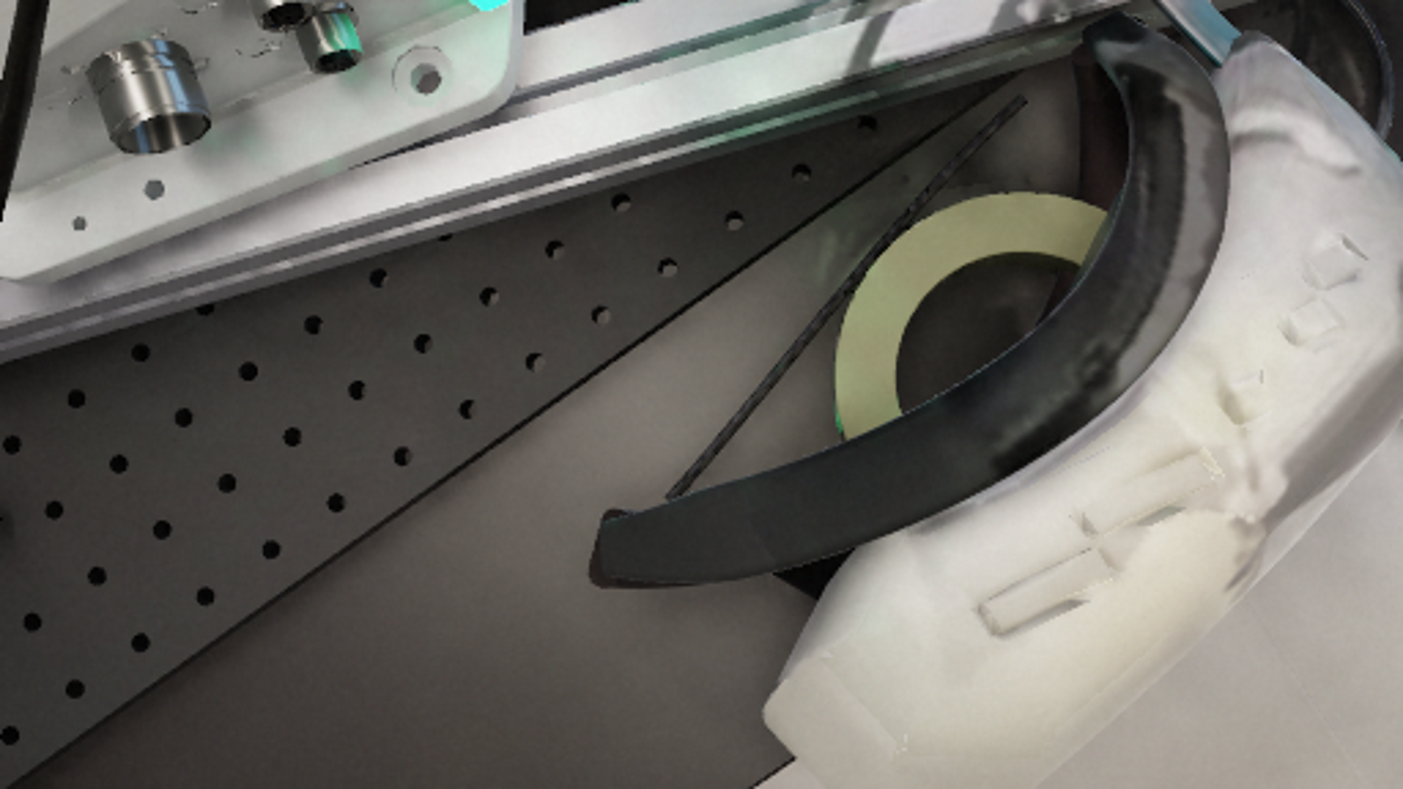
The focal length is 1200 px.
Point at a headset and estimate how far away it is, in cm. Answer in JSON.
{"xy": [927, 543], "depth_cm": 28.6}
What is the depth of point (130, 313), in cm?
36.6
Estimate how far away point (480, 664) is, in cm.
38.2
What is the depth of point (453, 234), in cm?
37.8
